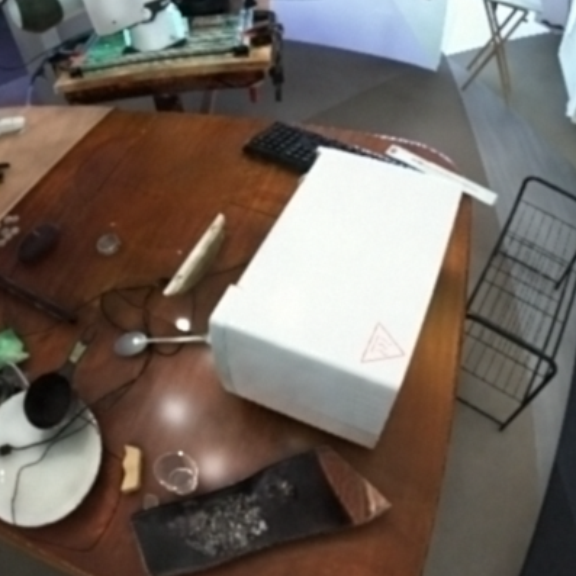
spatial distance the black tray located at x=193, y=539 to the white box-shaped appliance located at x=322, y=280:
36.6 centimetres
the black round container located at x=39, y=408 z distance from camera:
65.5 centimetres
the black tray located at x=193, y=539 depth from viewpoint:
56.2 centimetres
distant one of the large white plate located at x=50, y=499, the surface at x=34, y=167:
The surface at x=34, y=167
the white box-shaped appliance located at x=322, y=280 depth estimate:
57.1 centimetres
